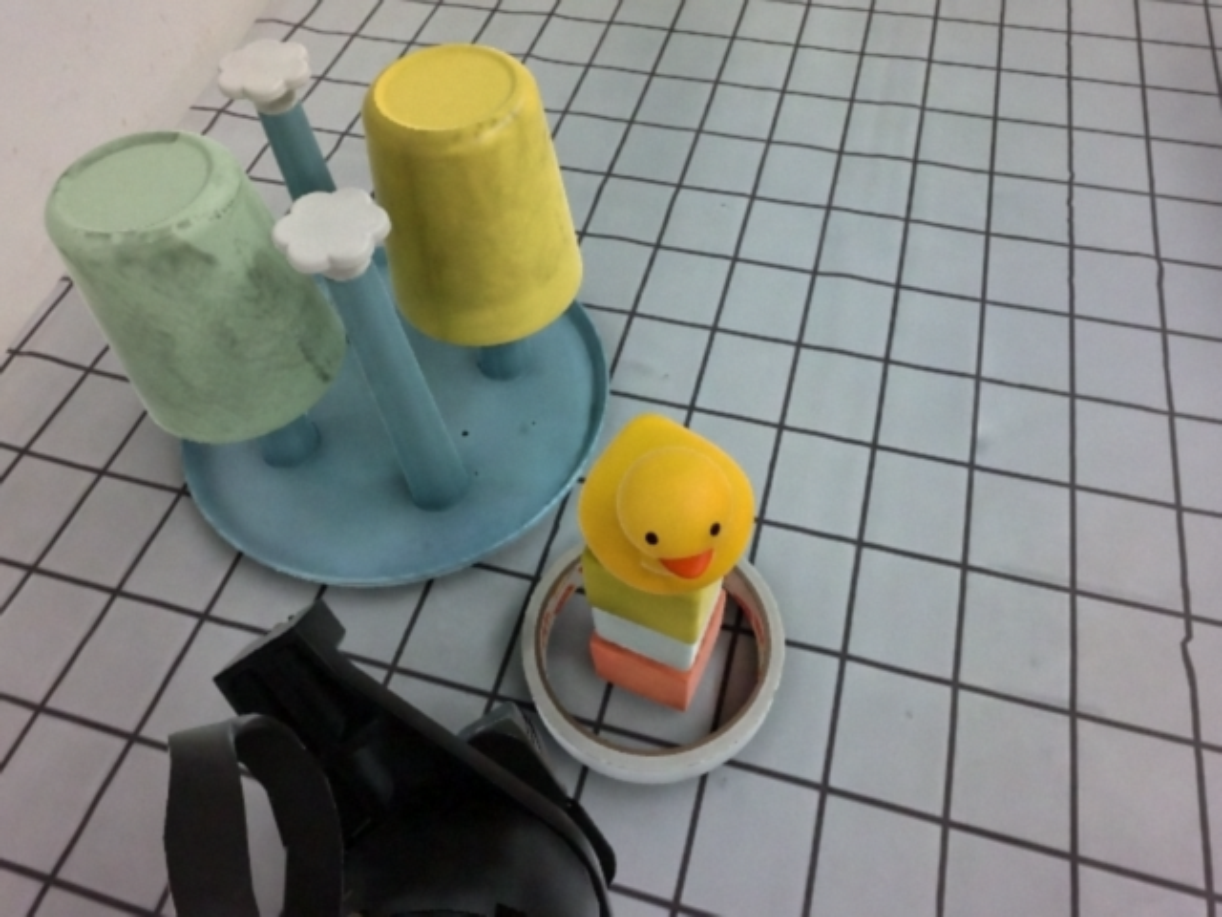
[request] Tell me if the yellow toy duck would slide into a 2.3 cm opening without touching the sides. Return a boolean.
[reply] false
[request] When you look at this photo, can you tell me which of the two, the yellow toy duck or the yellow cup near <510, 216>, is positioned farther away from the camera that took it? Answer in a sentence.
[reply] Out of the yellow toy duck and the yellow cup near <510, 216>, the one further from the camera is the yellow cup.
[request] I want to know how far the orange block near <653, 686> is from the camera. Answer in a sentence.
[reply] The orange block near <653, 686> is at a depth of 28.7 cm.
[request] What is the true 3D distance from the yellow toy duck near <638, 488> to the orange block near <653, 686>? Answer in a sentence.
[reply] The straight-line distance between the yellow toy duck near <638, 488> and the orange block near <653, 686> is 11.6 cm.
